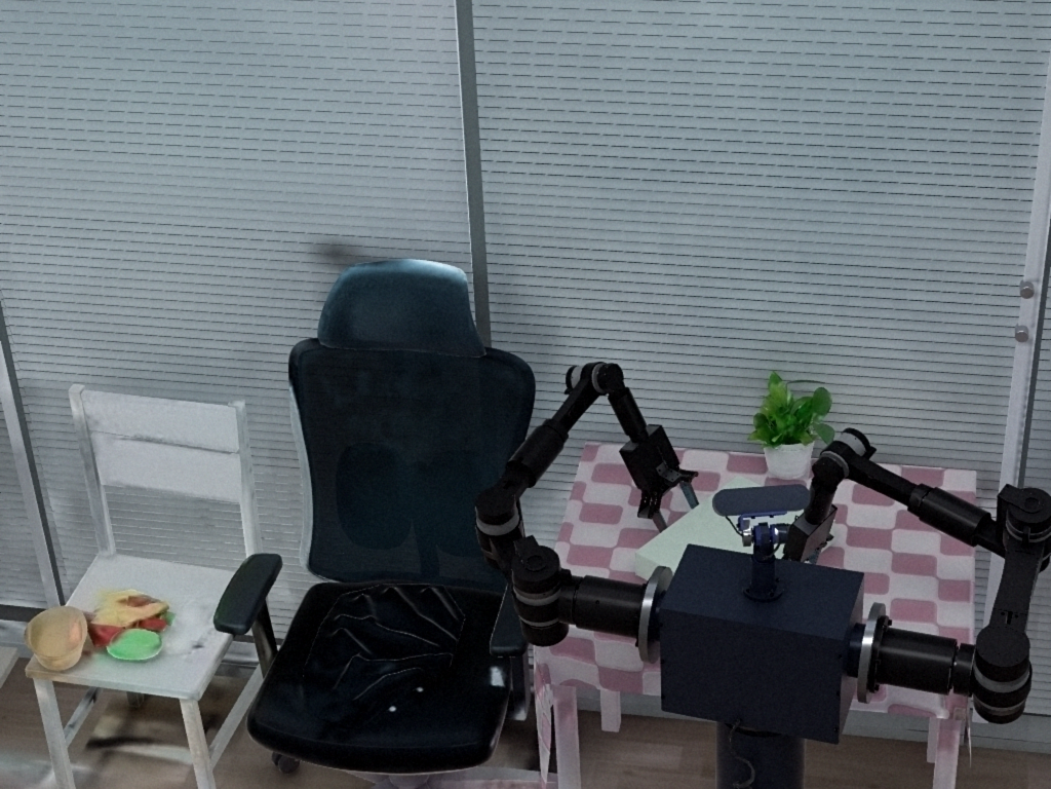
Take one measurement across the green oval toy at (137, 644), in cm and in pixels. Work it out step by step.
Actual size ≈ 11.1 cm
Endpoints: (110, 644), (163, 644)
Size in the image = 163 − 110 = 53 px
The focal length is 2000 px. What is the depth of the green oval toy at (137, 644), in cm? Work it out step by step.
Depth = focal length × actual size ÷ size in the image = 2000 × 11.1 ÷ 53 = 418.9 cm
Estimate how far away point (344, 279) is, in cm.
406.4
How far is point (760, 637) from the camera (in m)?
3.238
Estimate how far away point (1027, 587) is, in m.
3.227
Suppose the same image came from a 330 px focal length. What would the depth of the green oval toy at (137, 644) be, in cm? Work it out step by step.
Depth = focal length × actual size ÷ size in the image = 330 × 11.1 ÷ 53 = 69.1 cm
